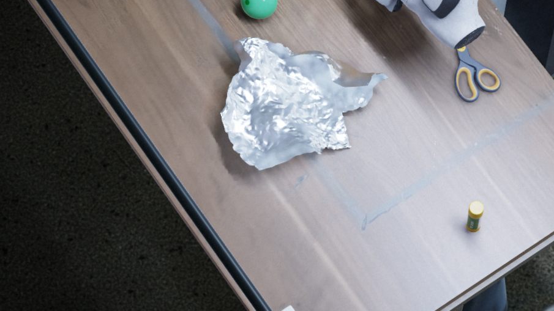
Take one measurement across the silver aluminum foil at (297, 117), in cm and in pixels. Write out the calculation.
True size ≈ 21.5 cm
Edges: (288, 160), (313, 50)
Size in pixels = √((313 − 288)² + (160 − 50)²) = 113 px
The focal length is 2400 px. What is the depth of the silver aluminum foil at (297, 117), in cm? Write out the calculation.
Distance from the camera = focal length × true size ÷ size in pixels = 2400 × 21.5 ÷ 113 = 456.6 cm
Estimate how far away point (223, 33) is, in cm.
457.1
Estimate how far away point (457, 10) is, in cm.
425.1
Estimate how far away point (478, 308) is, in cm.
505.2
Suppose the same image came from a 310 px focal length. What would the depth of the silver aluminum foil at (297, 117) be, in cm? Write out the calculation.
Distance from the camera = focal length × true size ÷ size in pixels = 310 × 21.5 ÷ 113 = 59.0 cm
